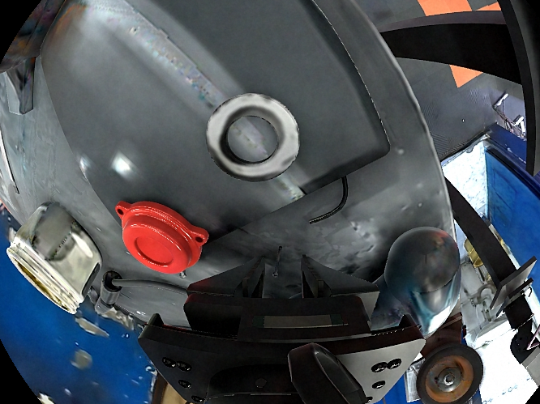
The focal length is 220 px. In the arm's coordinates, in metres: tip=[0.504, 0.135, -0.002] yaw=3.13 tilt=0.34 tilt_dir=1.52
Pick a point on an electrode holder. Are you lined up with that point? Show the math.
Electrode holder: at (107, 301)
Spot straight below the gripper: (283, 255)
Gap right in the image ≈ -0.238 m
Gap up in the image ≈ -0.099 m
Image right, in the arm's axes = (cos(yaw), sin(yaw)) = (cos(3.13), sin(3.13)) = (-1.000, 0.012)
Image up, in the arm's axes = (-sin(yaw), cos(yaw)) = (-0.012, -1.000)
Move = gap right × image right + gap up × image up = -0.238 × (-1.000, 0.012) + (-0.099) × (-0.012, -1.000) = (0.239, 0.096) m
Target = tip + move = (0.504, 0.135) + (0.239, 0.096) = (0.743, 0.231) m
Length of the move = √(0.239² + 0.096²) = 0.258 m
Lined up (within 0.02 m)? 0.258 ≥ 0.02, so no
